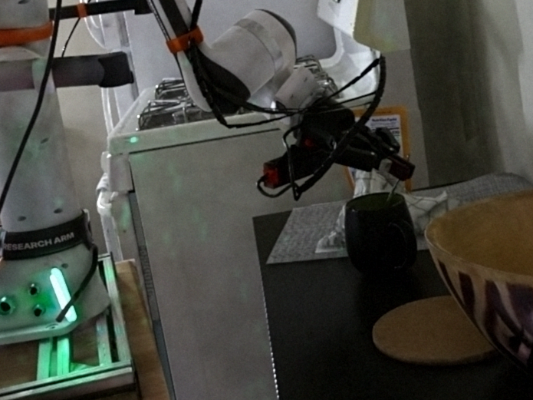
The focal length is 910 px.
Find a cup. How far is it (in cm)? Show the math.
Position in the image: (379, 243)
Opposite edges: (373, 192), (386, 277)
Span in the image = √((386 − 373)² + (277 − 192)²) = 86 px
True span ≈ 13.3 cm
Distance from the camera = focal length × true span ÷ span in the image = 910 × 13.3 ÷ 86 = 140.7 cm
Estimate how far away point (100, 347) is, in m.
1.177
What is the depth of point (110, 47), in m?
2.585
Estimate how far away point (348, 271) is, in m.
1.372
